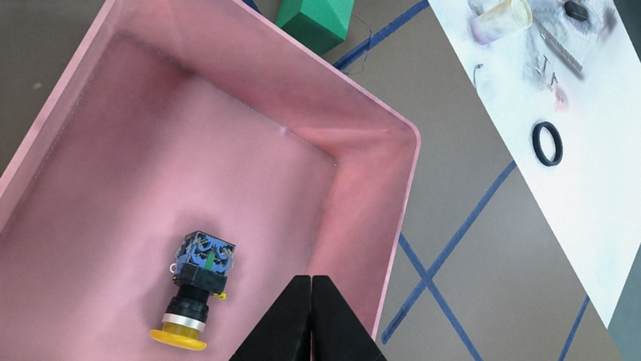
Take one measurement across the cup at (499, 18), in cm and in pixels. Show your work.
Actual span ≈ 4.9 cm
Edges: (495, 6), (506, 35)
Apparent span = sqrt((506 - 495)^2 + (35 - 6)^2) = 31 px
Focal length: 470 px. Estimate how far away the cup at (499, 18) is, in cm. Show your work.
Distance = focal length * actual span / apparent span = 470 * 4.9 / 31 = 74.3 cm
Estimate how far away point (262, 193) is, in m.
0.404
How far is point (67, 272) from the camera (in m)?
0.312
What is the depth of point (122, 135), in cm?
34.6
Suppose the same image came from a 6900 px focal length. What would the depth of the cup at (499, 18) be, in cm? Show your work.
Distance = focal length * actual span / apparent span = 6900 * 4.9 / 31 = 1090.6 cm
